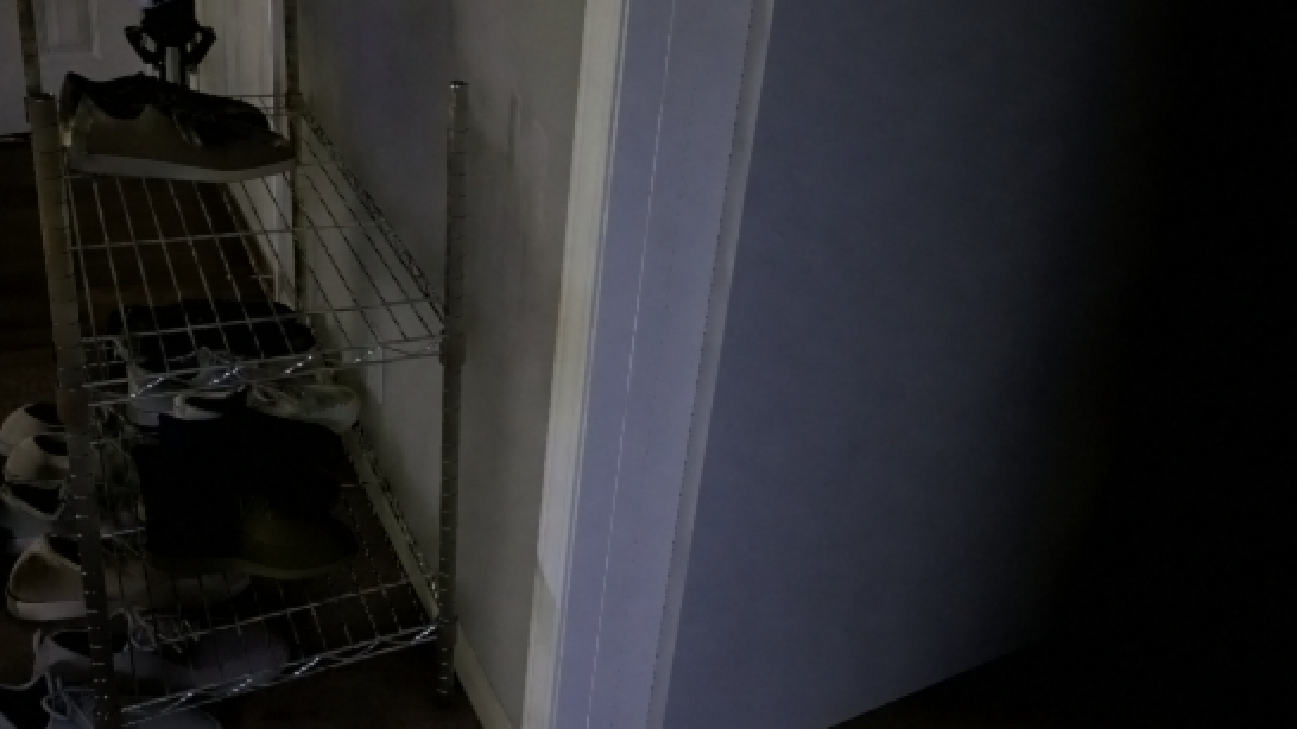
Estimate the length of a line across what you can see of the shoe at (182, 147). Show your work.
Real size ≈ 11.0 cm
Endpoints: (180, 180), (185, 102)
Apparent size = √((185 − 180)² + (180 − 102)²) = 78 px
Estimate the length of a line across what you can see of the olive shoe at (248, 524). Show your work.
Real size ≈ 10.8 cm
Endpoints: (247, 572), (250, 489)
Apparent size = √((250 − 247)² + (572 − 489)²) = 83 px
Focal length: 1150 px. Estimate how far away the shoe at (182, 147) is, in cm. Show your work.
Depth = focal length × real size ÷ apparent size = 1150 × 11.0 ÷ 78 = 162.2 cm
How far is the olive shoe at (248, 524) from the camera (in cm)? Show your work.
Depth = focal length × real size ÷ apparent size = 1150 × 10.8 ÷ 83 = 149.6 cm
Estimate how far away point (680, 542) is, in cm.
133.0
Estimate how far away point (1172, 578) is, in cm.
210.0
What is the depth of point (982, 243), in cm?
136.7
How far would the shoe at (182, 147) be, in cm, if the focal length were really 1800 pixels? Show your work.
Depth = focal length × real size ÷ apparent size = 1800 × 11.0 ÷ 78 = 253.8 cm
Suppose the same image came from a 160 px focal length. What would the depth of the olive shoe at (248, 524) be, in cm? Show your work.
Depth = focal length × real size ÷ apparent size = 160 × 10.8 ÷ 83 = 20.8 cm
